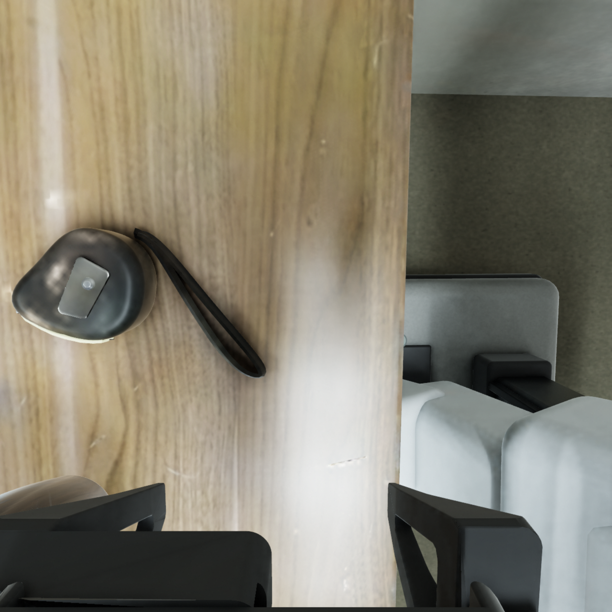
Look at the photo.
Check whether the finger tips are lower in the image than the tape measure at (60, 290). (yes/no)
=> yes
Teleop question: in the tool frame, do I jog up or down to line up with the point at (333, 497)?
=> down
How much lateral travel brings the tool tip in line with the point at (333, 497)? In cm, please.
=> 3.1 cm right
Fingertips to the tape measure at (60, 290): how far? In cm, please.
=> approx. 16.6 cm
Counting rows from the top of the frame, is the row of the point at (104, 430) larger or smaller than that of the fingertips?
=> smaller
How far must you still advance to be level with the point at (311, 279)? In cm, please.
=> approx. 11.8 cm
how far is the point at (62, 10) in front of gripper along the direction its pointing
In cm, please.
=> approx. 11.8 cm
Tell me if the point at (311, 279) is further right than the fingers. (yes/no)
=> yes
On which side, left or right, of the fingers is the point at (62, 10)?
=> left
